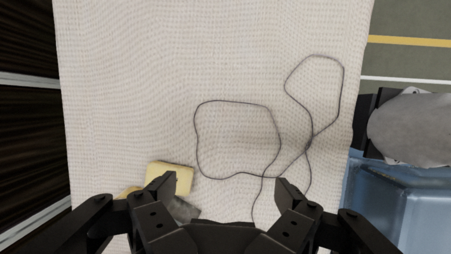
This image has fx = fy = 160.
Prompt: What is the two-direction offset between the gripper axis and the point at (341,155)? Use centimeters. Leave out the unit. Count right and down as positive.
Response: 28.2, 5.0

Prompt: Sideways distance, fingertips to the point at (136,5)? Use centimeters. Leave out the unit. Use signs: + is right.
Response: -20.9

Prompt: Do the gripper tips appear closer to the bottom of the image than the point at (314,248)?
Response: nope

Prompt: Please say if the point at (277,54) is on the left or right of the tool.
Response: right

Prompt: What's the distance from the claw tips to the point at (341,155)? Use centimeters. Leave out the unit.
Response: 38.8

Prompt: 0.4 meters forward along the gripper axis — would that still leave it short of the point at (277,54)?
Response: nope

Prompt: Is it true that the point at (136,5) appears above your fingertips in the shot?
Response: yep

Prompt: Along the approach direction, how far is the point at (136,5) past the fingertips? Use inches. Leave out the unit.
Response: 9.8

